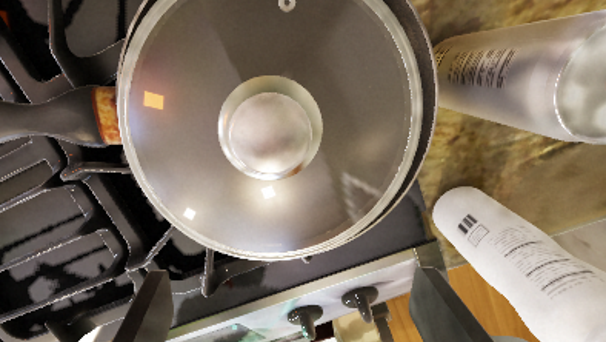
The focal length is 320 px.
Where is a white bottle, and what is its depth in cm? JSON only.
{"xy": [503, 244], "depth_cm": 22.3}
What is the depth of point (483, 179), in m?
0.307
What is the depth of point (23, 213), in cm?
34.5
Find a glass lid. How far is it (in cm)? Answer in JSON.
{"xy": [280, 70], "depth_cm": 17.9}
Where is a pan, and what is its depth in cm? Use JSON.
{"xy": [2, 120], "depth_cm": 20.1}
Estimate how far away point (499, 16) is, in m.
0.260
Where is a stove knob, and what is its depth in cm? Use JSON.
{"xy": [316, 311], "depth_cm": 38.5}
